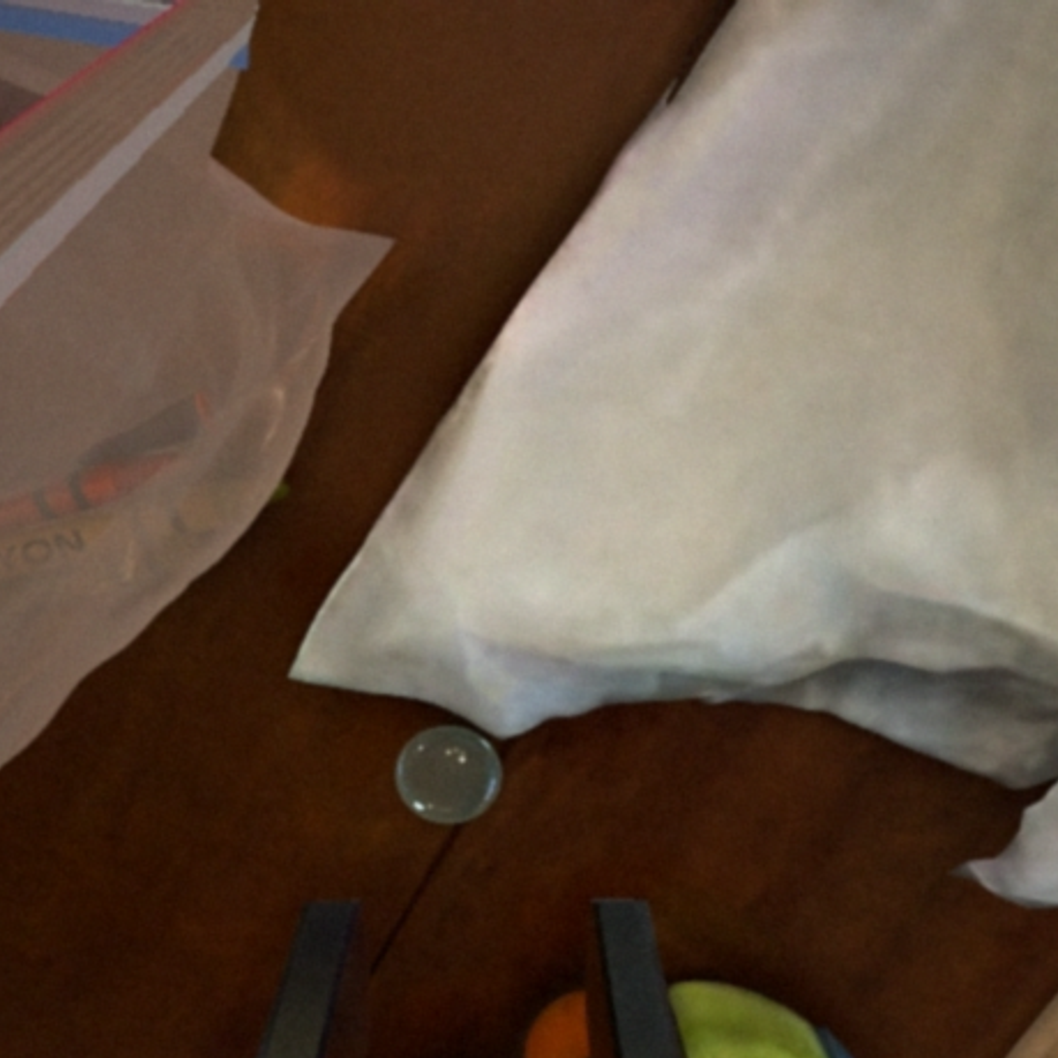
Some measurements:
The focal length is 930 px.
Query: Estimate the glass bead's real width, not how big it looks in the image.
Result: 2.0 centimetres
